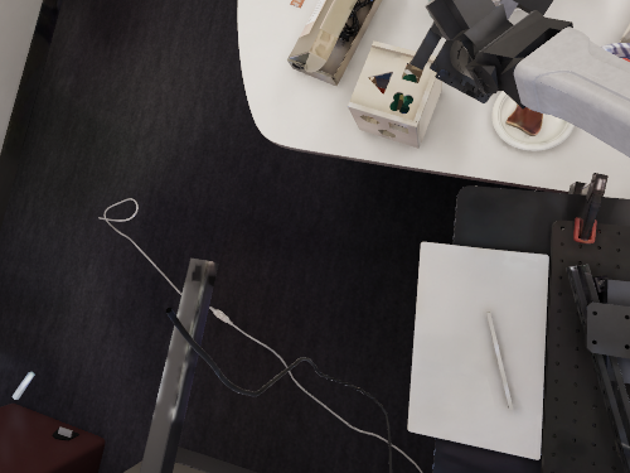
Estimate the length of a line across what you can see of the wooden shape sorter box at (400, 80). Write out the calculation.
Actual size: about 18.6 cm
Edge pixels: (380, 136), (412, 50)
Size in the image = sqrt((412 - 380)^2 + (136 - 50)^2) = 92 px
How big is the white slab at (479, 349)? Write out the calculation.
Actual size: about 30.1 cm
Edge pixels: (473, 446), (487, 248)
Size in the image = sqrt((487 - 473)^2 + (446 - 248)^2) = 198 px
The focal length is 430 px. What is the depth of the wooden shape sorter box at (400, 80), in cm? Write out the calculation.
Depth = focal length * actual size / size in the image = 430 * 18.6 / 92 = 86.9 cm
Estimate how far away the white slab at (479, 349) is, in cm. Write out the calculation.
Depth = focal length * actual size / size in the image = 430 * 30.1 / 198 = 65.4 cm
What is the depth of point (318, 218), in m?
1.720
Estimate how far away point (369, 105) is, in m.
0.819
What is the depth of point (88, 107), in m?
2.122
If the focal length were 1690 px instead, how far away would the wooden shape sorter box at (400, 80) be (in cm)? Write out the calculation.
Depth = focal length * actual size / size in the image = 1690 * 18.6 / 92 = 341.7 cm
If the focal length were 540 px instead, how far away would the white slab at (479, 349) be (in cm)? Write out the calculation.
Depth = focal length * actual size / size in the image = 540 * 30.1 / 198 = 82.1 cm
